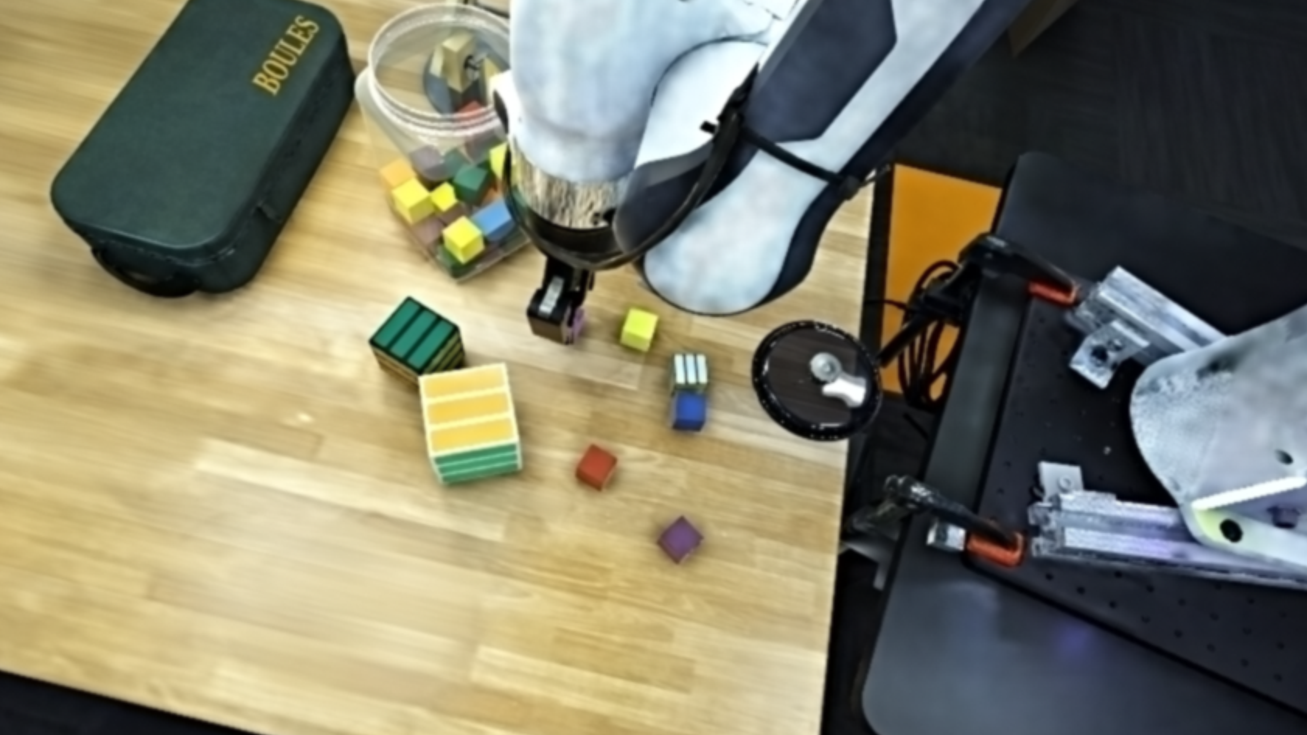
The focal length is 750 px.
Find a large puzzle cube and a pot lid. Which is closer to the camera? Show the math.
Large puzzle cube: pixel (465, 417), depth ≈ 57.9 cm
Pot lid: pixel (847, 386), depth ≈ 67.8 cm
Depths: 57.9 < 67.8
Closer: large puzzle cube
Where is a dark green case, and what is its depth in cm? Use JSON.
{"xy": [263, 107], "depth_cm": 67.7}
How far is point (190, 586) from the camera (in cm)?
57.8
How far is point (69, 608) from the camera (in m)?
0.564
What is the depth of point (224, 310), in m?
0.675
